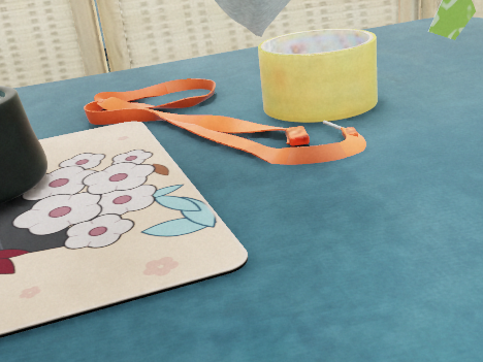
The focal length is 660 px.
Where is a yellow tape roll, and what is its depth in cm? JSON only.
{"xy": [348, 80], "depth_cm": 48.0}
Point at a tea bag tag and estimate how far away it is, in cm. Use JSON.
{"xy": [459, 10], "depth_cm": 34.3}
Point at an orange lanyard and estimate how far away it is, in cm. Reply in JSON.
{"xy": [291, 155], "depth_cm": 42.4}
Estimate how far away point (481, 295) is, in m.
0.272
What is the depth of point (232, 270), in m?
0.308
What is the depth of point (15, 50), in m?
0.997
